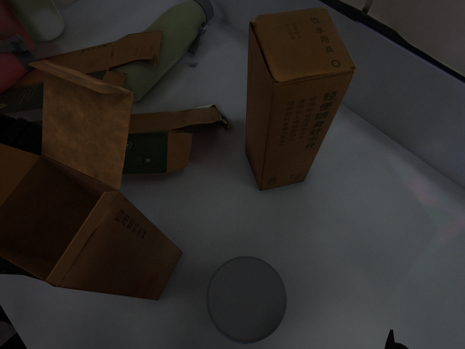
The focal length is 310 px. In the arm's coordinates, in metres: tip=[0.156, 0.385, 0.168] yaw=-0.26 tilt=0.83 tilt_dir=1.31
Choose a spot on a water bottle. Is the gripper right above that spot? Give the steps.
Water bottle: at (244, 280)
Where the gripper would land: (242, 341)
Gap right in the picture ≈ 0.002 m
Gap up in the picture ≈ 0.030 m
Picture right, in the arm's axes = (cos(yaw), sin(yaw)) = (cos(-0.26), sin(-0.26)) = (0.966, -0.257)
Picture up, in the arm's axes = (-sin(yaw), cos(yaw)) = (0.257, 0.966)
Move = gap right × picture right + gap up × picture up = 0.002 × (0.966, -0.257) + 0.030 × (0.257, 0.966) = (0.010, 0.028) m
New position = tip + move = (0.156, 0.385) + (0.010, 0.028) = (0.166, 0.413) m
Length of the move = √(0.010² + 0.028²) = 0.030 m
Lined up (within 0.02 m)? 0.030 ≥ 0.02, so no
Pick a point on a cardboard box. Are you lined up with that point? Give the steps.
Cardboard box: at (153, 152)
Where the gripper would land: (242, 341)
Gap right in the picture ≈ -0.107 m
Gap up in the picture ≈ 0.199 m
Picture right, in the arm's axes = (cos(yaw), sin(yaw)) = (cos(-0.26), sin(-0.26)) = (0.966, -0.257)
Picture up, in the arm's axes = (-sin(yaw), cos(yaw)) = (0.257, 0.966)
Move = gap right × picture right + gap up × picture up = -0.107 × (0.966, -0.257) + 0.199 × (0.257, 0.966) = (-0.052, 0.220) m
New position = tip + move = (0.156, 0.385) + (-0.052, 0.220) = (0.104, 0.605) m
Length of the move = √((-0.052)² + 0.220²) = 0.226 m
Lined up (within 0.02 m)? 0.226 ≥ 0.02, so no
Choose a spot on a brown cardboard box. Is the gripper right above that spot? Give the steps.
Brown cardboard box: at (107, 254)
Where the gripper would land: (242, 341)
Gap right in the picture ≈ -0.085 m
Gap up in the picture ≈ 0.049 m
Picture right, in the arm's axes = (cos(yaw), sin(yaw)) = (cos(-0.26), sin(-0.26)) = (0.966, -0.257)
Picture up, in the arm's axes = (-sin(yaw), cos(yaw)) = (0.257, 0.966)
Move = gap right × picture right + gap up × picture up = -0.085 × (0.966, -0.257) + 0.049 × (0.257, 0.966) = (-0.070, 0.069) m
New position = tip + move = (0.156, 0.385) + (-0.070, 0.069) = (0.086, 0.454) m
Length of the move = √((-0.070)² + 0.069²) = 0.098 m
Lined up (within 0.02 m)? 0.098 ≥ 0.02, so no
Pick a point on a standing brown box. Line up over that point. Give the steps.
Standing brown box: at (290, 101)
Where the gripper would land: (242, 341)
Gap right in the picture ≈ 0.041 m
Gap up in the picture ≈ 0.161 m
Picture right, in the arm's axes = (cos(yaw), sin(yaw)) = (cos(-0.26), sin(-0.26)) = (0.966, -0.257)
Picture up, in the arm's axes = (-sin(yaw), cos(yaw)) = (0.257, 0.966)
Move = gap right × picture right + gap up × picture up = 0.041 × (0.966, -0.257) + 0.161 × (0.257, 0.966) = (0.081, 0.145) m
New position = tip + move = (0.156, 0.385) + (0.081, 0.145) = (0.237, 0.530) m
Length of the move = √(0.081² + 0.145²) = 0.166 m
Already lined up (within 0.02 m)? 0.166 ≥ 0.02, so no
